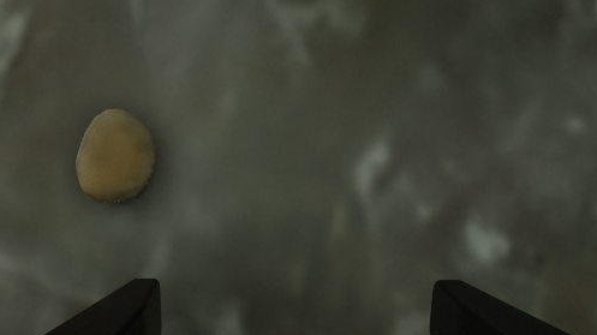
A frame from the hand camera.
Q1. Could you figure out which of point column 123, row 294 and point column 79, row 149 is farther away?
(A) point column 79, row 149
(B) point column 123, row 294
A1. (A) point column 79, row 149

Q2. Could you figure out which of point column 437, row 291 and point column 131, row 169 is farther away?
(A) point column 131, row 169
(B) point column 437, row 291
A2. (A) point column 131, row 169

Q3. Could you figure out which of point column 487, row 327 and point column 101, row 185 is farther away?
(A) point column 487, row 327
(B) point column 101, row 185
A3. (B) point column 101, row 185

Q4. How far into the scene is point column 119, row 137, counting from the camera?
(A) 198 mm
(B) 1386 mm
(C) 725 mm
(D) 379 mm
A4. (A) 198 mm

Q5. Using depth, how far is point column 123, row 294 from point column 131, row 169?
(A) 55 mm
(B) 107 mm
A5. (B) 107 mm

